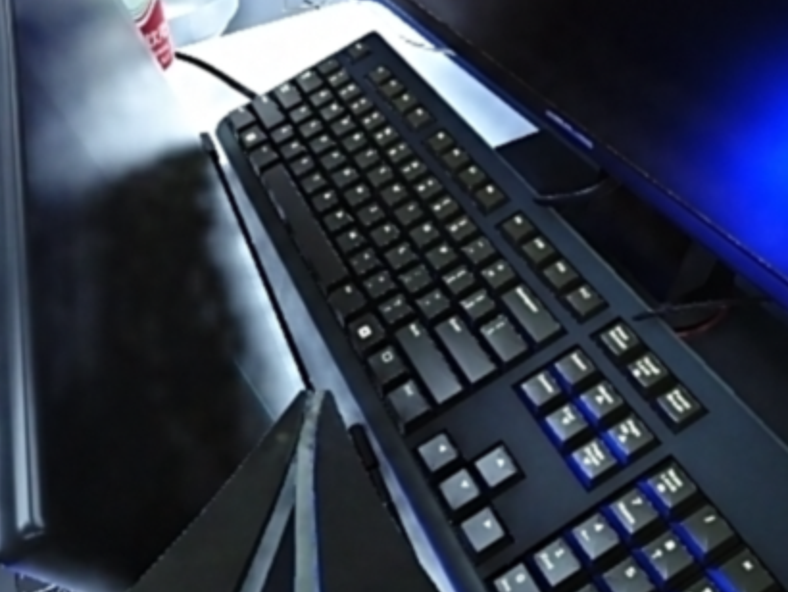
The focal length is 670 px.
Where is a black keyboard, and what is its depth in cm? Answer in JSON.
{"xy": [541, 506], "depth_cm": 28.7}
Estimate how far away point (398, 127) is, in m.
0.45
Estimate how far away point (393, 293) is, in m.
0.37
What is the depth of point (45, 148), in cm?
11.6
